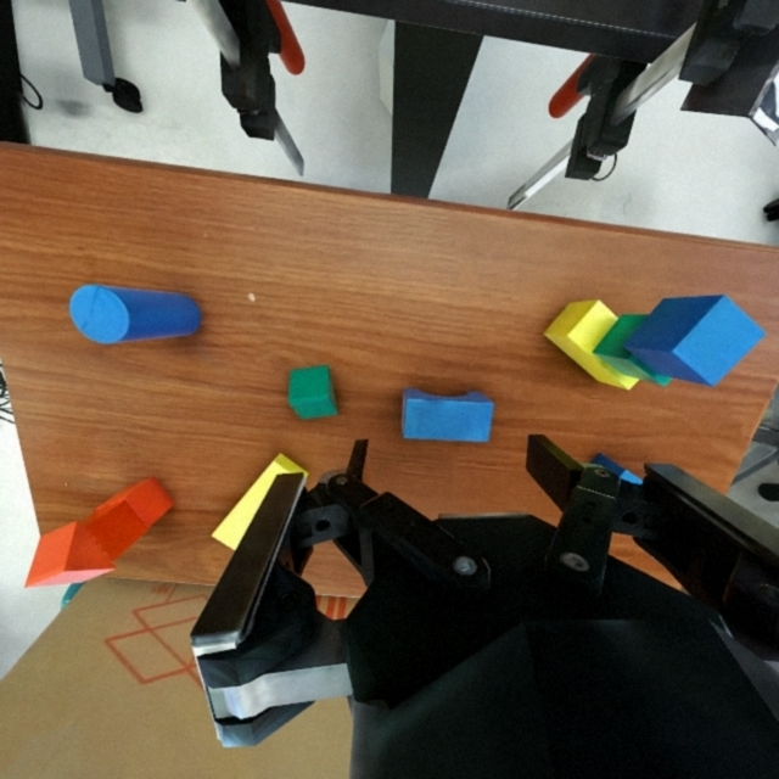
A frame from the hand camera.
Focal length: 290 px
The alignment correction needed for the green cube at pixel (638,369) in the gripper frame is 10.9 centimeters right and 4.3 centimeters up.
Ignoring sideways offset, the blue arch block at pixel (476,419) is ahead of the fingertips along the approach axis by 3.2 centimeters.
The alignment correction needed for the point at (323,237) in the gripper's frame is 7.7 centimeters left and 12.3 centimeters up.
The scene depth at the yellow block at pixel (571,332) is 18.5 centimeters.
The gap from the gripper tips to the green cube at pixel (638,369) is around 11.7 centimeters.
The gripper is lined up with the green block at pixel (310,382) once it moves 8.9 centimeters left and 2.4 centimeters up.
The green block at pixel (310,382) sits 21.1 centimeters from the camera.
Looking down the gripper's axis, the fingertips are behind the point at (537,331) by 6.2 centimeters.
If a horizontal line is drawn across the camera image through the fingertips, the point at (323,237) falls above it.
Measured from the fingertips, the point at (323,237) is 15.7 centimeters away.
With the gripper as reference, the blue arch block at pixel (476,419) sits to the right.
